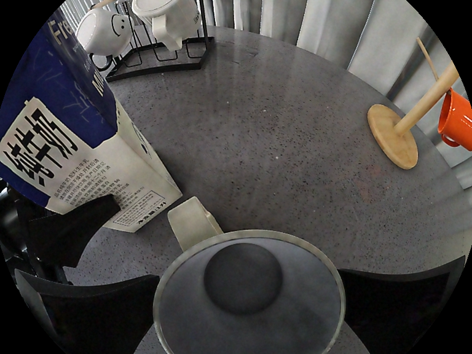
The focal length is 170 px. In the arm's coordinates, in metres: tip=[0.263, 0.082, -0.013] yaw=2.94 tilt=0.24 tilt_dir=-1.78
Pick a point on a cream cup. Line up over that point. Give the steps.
Cream cup: pixel (281, 284)
Where the gripper would land: (243, 273)
Offset right in the picture ≈ 0.034 m
Offset up in the picture ≈ -0.011 m
Picture right, in the arm's axes = (cos(yaw), sin(yaw)) = (cos(2.94), sin(2.94)) = (-0.980, 0.200)
Picture up, in the arm's axes = (-sin(yaw), cos(yaw)) = (-0.200, -0.980)
Move = offset right × picture right + offset up × picture up = 0.034 × (-0.980, 0.200) + (-0.011) × (-0.200, -0.980) = (-0.031, 0.018) m
Goal = tip + move = (0.263, 0.082) + (-0.031, 0.018) = (0.232, 0.100) m
Distance to move = √((-0.031)² + 0.018²) = 0.036 m
Lined up to begin with (within 0.02 m)? 0.036 ≥ 0.02, so no
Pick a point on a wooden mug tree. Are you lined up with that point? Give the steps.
Wooden mug tree: pixel (394, 143)
Where the gripper would land: (243, 273)
Offset right in the picture ≈ 0.243 m
Offset up in the picture ≈ 0.147 m
Picture right, in the arm's axes = (cos(yaw), sin(yaw)) = (cos(2.94), sin(2.94)) = (-0.980, 0.200)
Picture up, in the arm's axes = (-sin(yaw), cos(yaw)) = (-0.200, -0.980)
Move = offset right × picture right + offset up × picture up = 0.243 × (-0.980, 0.200) + 0.147 × (-0.200, -0.980) = (-0.268, -0.095) m
Goal = tip + move = (0.263, 0.082) + (-0.268, -0.095) = (-0.005, -0.013) m
Distance to move = √((-0.268)² + (-0.095)²) = 0.284 m
Lined up (within 0.02 m)? 0.284 ≥ 0.02, so no
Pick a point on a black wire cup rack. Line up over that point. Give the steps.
Black wire cup rack: pixel (148, 70)
Where the gripper would land: (243, 273)
Offset right in the picture ≈ -0.169 m
Offset up in the picture ≈ 0.302 m
Picture right, in the arm's axes = (cos(yaw), sin(yaw)) = (cos(2.94), sin(2.94)) = (-0.980, 0.200)
Picture up, in the arm's axes = (-sin(yaw), cos(yaw)) = (-0.200, -0.980)
Move = offset right × picture right + offset up × picture up = -0.169 × (-0.980, 0.200) + 0.302 × (-0.200, -0.980) = (0.105, -0.330) m
Goal = tip + move = (0.263, 0.082) + (0.105, -0.330) = (0.368, -0.248) m
Distance to move = √(0.105² + (-0.330)²) = 0.346 m
Lined up to begin with (within 0.02 m)? 0.346 ≥ 0.02, so no
